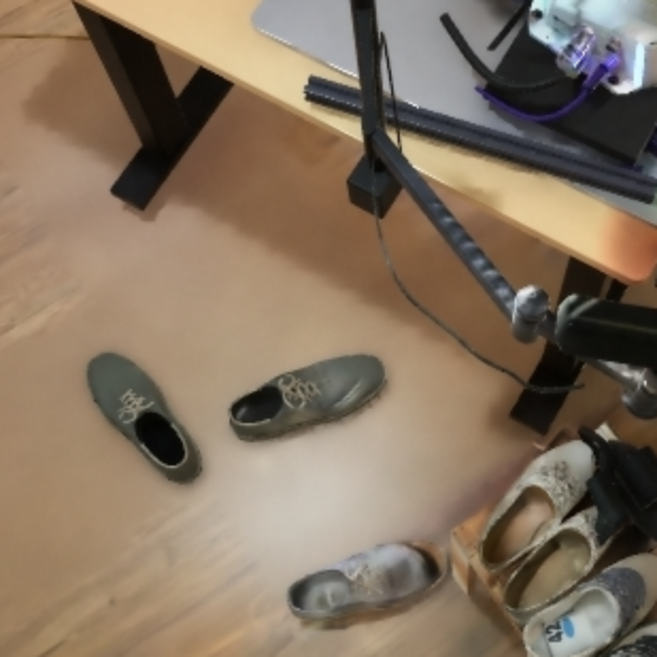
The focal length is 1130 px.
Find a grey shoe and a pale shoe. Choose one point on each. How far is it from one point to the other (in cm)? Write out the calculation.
Grey shoe: at (107, 371), depth ≈ 212.9 cm
Pale shoe: at (504, 526), depth ≈ 159.2 cm
Offset across the image ≈ 73.2 cm
Depth offset = 212.9 - 159.2 = 53.7 cm
Distance = √(offset across the image² + depth offset²) = √(73.2² + 53.7²) = 90.8 cm
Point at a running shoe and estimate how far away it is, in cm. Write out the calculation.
Pixel: (388, 573)
Edge pixels: (289, 609), (445, 557)
Size in pixels = √((445 - 289)² + (609 - 557)²) = 164 px
True size ≈ 28.7 cm
Distance = focal length × true size / size in pixels = 1130 × 28.7 / 164 = 197.8 cm
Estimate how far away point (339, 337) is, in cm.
219.3
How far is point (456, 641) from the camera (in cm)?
198.4
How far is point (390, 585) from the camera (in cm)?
196.2
